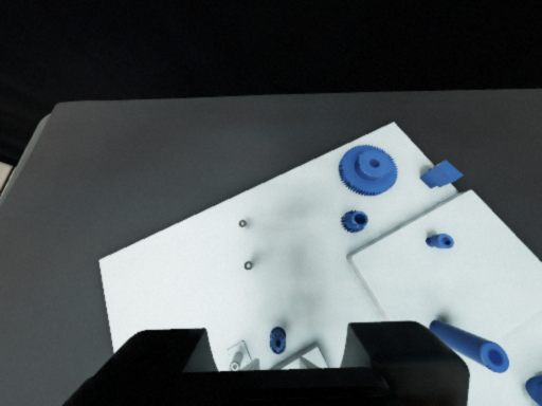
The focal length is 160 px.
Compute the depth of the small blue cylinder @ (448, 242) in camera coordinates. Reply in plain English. The picture puts the small blue cylinder @ (448, 242) at a depth of 0.143 m.
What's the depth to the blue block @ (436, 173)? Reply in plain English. The distance between the lens and the blue block @ (436, 173) is 0.171 m.
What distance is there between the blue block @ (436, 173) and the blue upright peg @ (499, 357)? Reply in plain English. The 3D distance between the blue block @ (436, 173) and the blue upright peg @ (499, 357) comes to 0.147 m.
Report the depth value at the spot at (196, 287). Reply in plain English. Looking through the camera, the spot at (196, 287) is about 0.163 m away.
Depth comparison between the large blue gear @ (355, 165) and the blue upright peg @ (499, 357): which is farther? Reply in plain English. Of the large blue gear @ (355, 165) and the blue upright peg @ (499, 357), the one farther from the camera is the large blue gear.
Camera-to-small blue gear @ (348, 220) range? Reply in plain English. The small blue gear @ (348, 220) sits 0.165 m from the camera.
